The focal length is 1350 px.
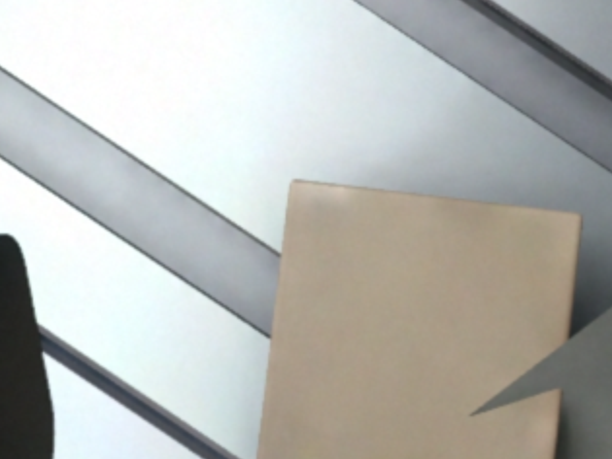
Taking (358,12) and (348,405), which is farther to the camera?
(358,12)

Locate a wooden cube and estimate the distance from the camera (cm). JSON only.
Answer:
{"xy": [391, 317], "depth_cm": 13.1}

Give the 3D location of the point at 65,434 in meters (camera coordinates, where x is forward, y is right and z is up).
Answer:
(0.166, -0.029, -0.025)

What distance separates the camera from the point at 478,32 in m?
0.171

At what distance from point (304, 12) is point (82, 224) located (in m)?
0.037

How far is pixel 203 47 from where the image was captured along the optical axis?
0.166m

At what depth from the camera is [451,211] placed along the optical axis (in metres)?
0.131

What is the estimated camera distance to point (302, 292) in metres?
0.132

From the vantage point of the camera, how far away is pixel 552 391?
12.9 cm

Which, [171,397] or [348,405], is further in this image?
[171,397]

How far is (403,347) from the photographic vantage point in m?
0.131

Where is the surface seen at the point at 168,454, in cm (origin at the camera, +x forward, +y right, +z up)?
(16.4, -1.7, -2.7)

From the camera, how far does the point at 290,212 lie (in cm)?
13.2

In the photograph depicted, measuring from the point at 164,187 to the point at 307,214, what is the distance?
46mm

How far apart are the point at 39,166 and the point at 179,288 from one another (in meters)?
0.027

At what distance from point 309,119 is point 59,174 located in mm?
35

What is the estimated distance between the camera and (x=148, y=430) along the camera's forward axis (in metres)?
0.165
